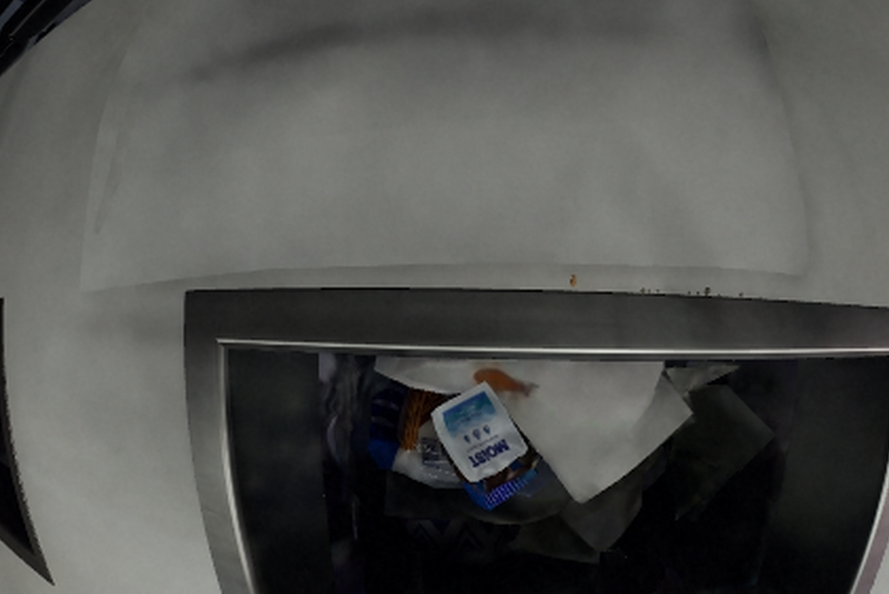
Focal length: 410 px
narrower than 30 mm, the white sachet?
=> nope
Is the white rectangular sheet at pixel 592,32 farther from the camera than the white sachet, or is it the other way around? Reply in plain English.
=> The white sachet.
